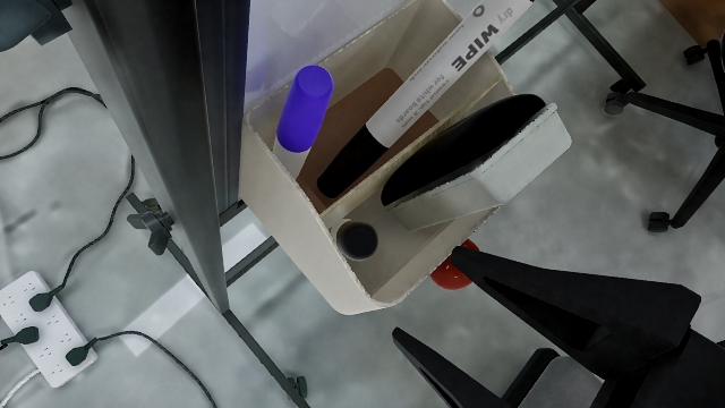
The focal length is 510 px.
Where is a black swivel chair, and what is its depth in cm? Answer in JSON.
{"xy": [651, 104], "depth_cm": 142.6}
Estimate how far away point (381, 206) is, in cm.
32.4
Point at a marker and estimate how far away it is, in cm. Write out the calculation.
Location: (355, 247)
Edges: (354, 219), (354, 260)
Span in the image = 260 - 219 = 41 px
Actual span ≈ 1.7 cm
Depth = focal length * actual span / span in the image = 510 * 1.7 / 41 = 21.1 cm
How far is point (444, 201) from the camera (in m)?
0.252
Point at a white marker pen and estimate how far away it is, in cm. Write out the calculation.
Location: (476, 41)
Edges: (408, 77), (434, 103)
Span in the image = sqrt((434 - 408)^2 + (103 - 77)^2) = 37 px
Actual span ≈ 1.7 cm
Depth = focal length * actual span / span in the image = 510 * 1.7 / 37 = 23.4 cm
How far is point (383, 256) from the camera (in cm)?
31.4
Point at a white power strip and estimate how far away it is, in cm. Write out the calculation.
Location: (45, 325)
Edges: (9, 283), (73, 376)
Span in the image = sqrt((73 - 9)^2 + (376 - 283)^2) = 113 px
Actual span ≈ 22.4 cm
Depth = focal length * actual span / span in the image = 510 * 22.4 / 113 = 101.1 cm
